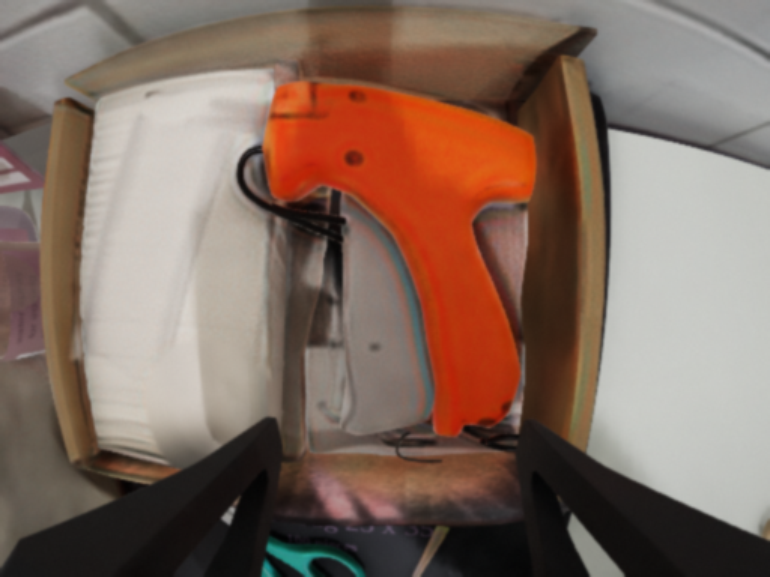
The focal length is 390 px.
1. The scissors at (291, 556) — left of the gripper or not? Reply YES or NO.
YES.
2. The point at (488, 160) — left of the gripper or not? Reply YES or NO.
NO.
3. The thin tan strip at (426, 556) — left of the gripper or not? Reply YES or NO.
NO.
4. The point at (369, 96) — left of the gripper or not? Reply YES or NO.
YES.
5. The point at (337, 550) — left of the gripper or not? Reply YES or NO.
YES.
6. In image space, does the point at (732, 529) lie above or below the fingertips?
Below.
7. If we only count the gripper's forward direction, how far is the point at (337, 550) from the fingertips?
1.1 inches.
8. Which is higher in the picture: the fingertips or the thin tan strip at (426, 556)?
The fingertips.
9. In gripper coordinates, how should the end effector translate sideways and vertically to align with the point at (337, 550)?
1.2 inches left, then 4.6 inches down.
